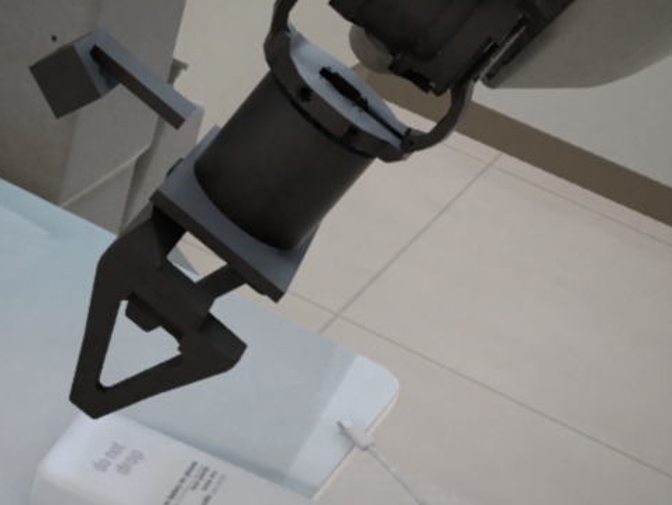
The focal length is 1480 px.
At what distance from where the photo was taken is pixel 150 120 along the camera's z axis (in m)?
1.132

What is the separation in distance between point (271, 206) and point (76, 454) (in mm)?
180

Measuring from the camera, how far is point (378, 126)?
23.57 inches

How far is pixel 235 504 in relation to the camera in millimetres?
701

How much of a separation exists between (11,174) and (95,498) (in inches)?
15.95

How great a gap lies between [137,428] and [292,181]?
0.641ft

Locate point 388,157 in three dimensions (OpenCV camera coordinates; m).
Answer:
(0.021, -0.038, 0.595)

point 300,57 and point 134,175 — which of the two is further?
point 134,175

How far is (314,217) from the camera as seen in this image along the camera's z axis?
611 mm

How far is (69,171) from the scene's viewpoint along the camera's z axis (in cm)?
102.8

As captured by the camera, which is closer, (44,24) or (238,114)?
(238,114)

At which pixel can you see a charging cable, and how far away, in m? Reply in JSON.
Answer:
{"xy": [357, 435], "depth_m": 0.812}

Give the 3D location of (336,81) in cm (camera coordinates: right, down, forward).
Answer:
(0.0, -7.2, 61.9)

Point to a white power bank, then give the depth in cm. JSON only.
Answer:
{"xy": [169, 491], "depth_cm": 69.5}

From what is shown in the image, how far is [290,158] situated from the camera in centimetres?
59.0

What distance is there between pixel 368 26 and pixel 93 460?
0.837ft

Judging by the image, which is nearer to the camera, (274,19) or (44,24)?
(274,19)

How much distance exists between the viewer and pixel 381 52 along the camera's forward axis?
1.988ft

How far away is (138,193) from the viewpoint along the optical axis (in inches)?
51.92
